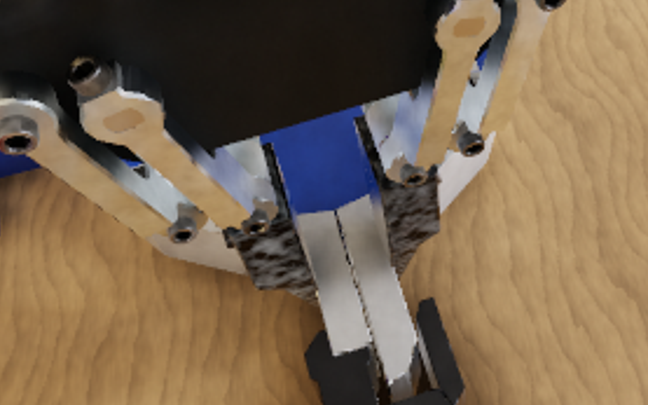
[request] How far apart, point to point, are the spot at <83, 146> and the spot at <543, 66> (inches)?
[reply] Approx. 7.0 inches
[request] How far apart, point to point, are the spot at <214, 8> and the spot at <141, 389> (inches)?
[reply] Approx. 5.4 inches
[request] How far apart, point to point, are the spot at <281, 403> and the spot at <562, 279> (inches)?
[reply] Approx. 3.3 inches
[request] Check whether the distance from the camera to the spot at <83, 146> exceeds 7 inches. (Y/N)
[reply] N
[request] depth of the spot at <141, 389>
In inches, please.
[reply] Approx. 8.8 inches
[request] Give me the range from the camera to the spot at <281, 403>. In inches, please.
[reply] Approx. 8.5 inches
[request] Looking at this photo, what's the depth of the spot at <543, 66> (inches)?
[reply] Approx. 10.2 inches
